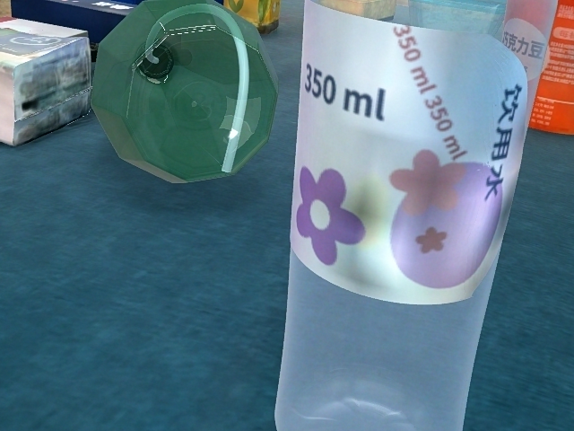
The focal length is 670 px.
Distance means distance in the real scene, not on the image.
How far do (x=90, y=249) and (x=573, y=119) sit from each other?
1.279 ft

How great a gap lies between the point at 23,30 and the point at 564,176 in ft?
1.472

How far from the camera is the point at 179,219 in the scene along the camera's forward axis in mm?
335

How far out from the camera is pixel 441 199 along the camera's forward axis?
146 millimetres

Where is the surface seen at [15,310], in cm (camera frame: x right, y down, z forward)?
(-10.3, 3.6, 25.5)

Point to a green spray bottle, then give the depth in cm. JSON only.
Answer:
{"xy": [214, 109], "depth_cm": 31.9}

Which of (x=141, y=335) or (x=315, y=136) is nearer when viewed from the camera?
(x=315, y=136)

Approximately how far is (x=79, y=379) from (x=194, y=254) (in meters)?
0.093

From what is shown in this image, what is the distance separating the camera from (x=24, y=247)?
11.67 inches

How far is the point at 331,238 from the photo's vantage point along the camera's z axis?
0.518ft

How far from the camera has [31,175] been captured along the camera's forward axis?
36.3 cm

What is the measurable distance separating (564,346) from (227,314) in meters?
0.135

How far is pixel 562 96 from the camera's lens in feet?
1.683

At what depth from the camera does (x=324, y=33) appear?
0.144 meters

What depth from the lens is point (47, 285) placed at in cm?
27.2

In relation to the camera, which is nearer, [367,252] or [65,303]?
[367,252]

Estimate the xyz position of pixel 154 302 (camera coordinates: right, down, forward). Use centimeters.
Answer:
(-5.3, 3.4, 26.9)

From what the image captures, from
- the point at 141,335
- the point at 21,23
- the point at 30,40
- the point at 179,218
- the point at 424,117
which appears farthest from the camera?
the point at 21,23
